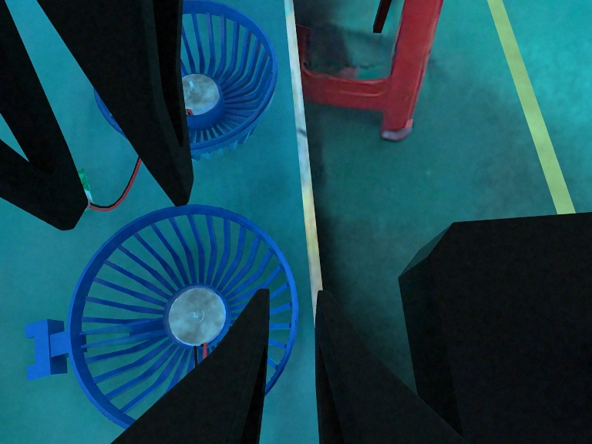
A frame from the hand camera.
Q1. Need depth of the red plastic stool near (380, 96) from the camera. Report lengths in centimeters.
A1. 94.5 cm

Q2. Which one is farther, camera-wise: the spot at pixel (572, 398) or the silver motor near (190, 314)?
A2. the spot at pixel (572, 398)

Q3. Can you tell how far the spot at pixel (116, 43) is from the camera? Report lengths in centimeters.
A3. 6.4 cm

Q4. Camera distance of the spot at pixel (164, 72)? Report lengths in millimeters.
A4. 99 mm

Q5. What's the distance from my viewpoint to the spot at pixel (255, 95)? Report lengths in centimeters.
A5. 21.0 cm

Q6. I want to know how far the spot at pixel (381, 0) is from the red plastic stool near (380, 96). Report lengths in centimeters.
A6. 32.8 cm

